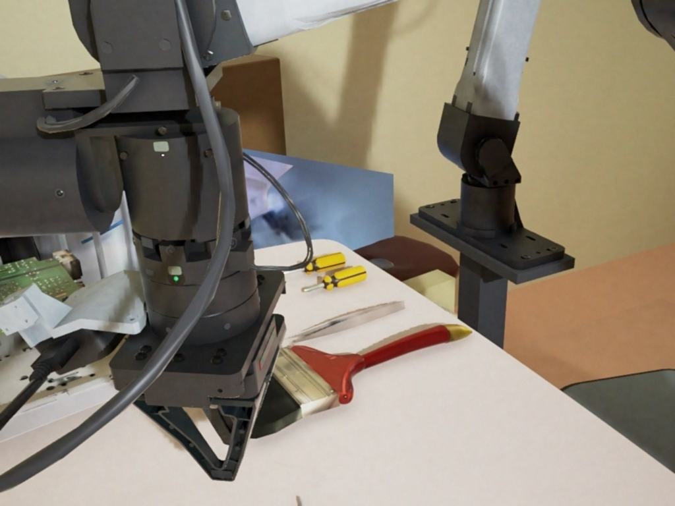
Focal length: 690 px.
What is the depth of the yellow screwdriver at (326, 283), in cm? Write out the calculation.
True size: about 7.1 cm
Opposite edges: (303, 290), (366, 271)
Size in the image = sqrt((366 - 303)^2 + (290 - 271)^2) = 66 px
Depth = focal length * true size / size in the image = 690 * 7.1 / 66 = 74.2 cm
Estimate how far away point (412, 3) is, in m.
1.568
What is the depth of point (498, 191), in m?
0.771
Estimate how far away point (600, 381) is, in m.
0.913
